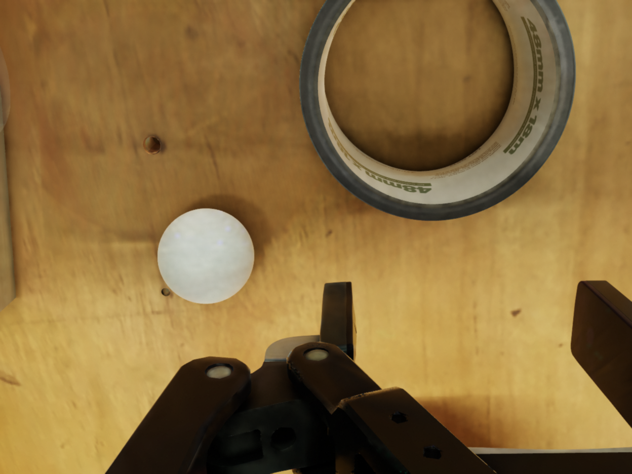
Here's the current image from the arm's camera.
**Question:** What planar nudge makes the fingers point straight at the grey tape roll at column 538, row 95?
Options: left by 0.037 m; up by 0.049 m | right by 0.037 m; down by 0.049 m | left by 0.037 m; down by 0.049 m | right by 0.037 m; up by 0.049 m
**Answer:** right by 0.037 m; up by 0.049 m

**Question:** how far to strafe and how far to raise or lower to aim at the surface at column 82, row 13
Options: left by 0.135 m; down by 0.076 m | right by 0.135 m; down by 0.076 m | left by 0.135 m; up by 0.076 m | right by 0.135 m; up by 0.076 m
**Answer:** left by 0.135 m; up by 0.076 m

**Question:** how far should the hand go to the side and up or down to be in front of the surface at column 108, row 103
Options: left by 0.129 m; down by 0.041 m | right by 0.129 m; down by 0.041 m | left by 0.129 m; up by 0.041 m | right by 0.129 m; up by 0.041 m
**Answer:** left by 0.129 m; up by 0.041 m

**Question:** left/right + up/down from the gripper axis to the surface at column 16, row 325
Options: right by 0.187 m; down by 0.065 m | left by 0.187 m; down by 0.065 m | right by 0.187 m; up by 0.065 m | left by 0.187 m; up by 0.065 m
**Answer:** left by 0.187 m; down by 0.065 m

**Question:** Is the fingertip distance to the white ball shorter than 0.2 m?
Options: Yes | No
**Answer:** Yes

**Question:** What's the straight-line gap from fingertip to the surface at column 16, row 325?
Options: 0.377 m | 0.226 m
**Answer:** 0.226 m

